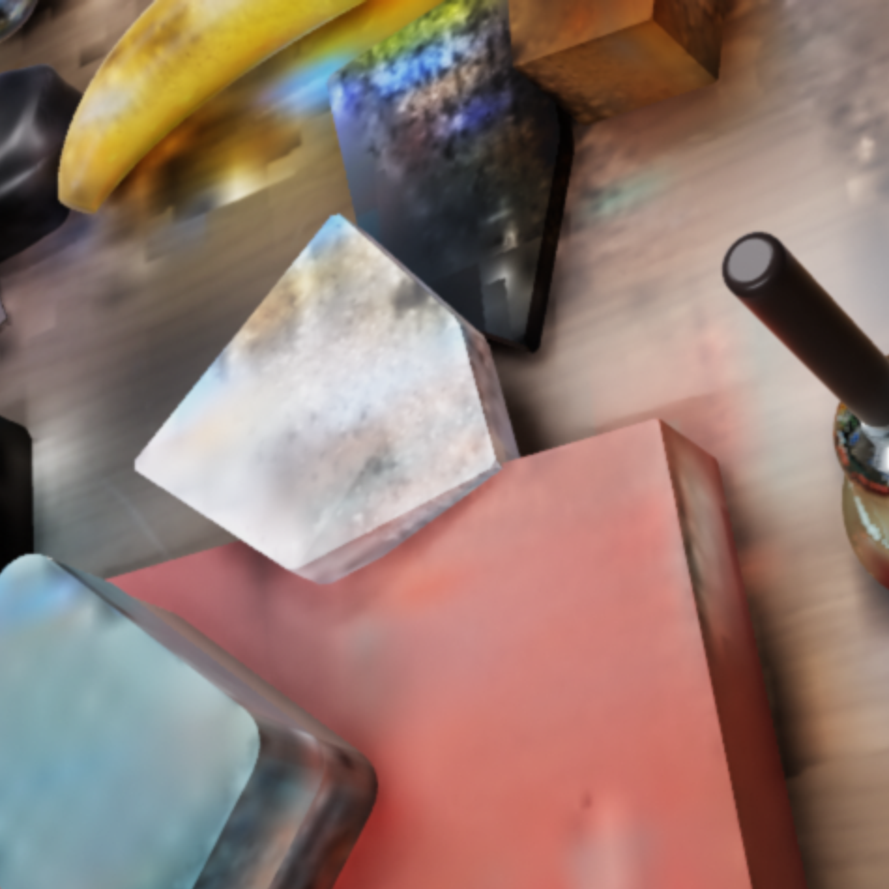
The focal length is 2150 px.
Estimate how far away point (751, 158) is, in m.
0.584
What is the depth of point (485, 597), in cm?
54.3
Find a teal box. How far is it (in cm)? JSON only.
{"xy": [113, 830], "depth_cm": 51.5}
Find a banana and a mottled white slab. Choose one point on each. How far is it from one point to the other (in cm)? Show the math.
Banana: pixel (173, 79), depth ≈ 67.7 cm
Mottled white slab: pixel (358, 403), depth ≈ 56.8 cm
Gap in the image plane ≈ 13.0 cm
Depth gap = 67.7 - 56.8 = 10.9 cm
Distance = sqrt(gap in the image plane^2 + depth gap^2) = sqrt(13.0^2 + 10.9^2) = 17.0 cm
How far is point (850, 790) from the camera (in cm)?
51.4
